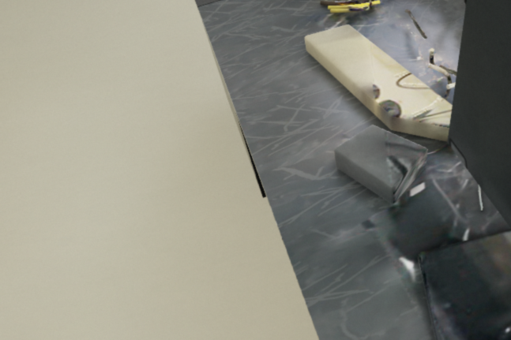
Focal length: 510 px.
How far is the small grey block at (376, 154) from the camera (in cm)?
63.9
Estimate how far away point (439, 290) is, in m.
0.528
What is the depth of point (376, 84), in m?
0.718
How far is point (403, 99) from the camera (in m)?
0.691
